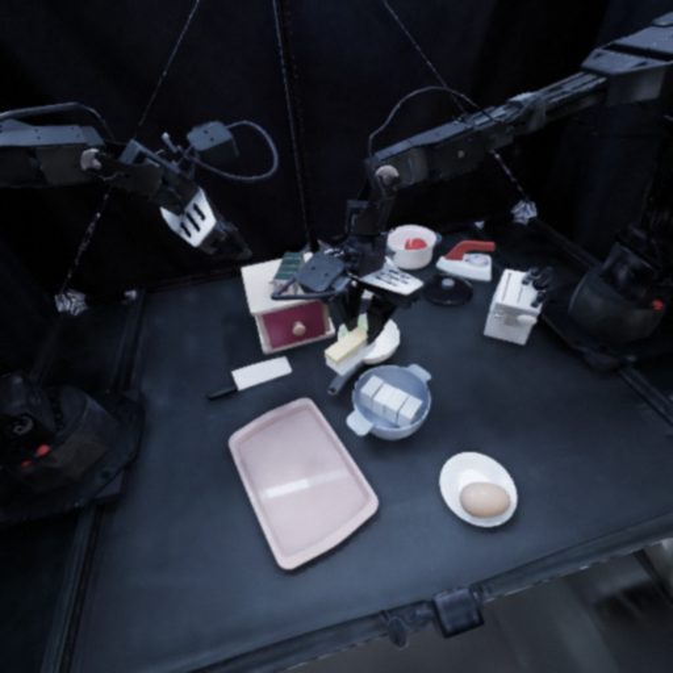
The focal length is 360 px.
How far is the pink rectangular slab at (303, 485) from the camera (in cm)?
53.4
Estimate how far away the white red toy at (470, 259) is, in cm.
81.0
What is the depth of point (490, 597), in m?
0.409
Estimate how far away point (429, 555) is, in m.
0.441
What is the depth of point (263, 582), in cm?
43.3
